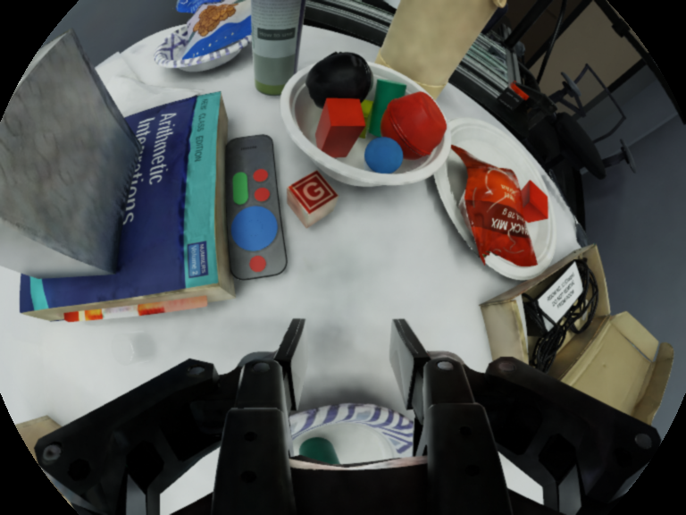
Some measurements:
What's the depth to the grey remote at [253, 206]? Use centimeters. about 20.1 cm
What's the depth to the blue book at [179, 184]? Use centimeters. about 15.7 cm
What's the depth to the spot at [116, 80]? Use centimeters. about 17.6 cm
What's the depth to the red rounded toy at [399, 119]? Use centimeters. about 18.2 cm
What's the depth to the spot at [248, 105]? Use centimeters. about 23.6 cm
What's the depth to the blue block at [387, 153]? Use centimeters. about 17.9 cm
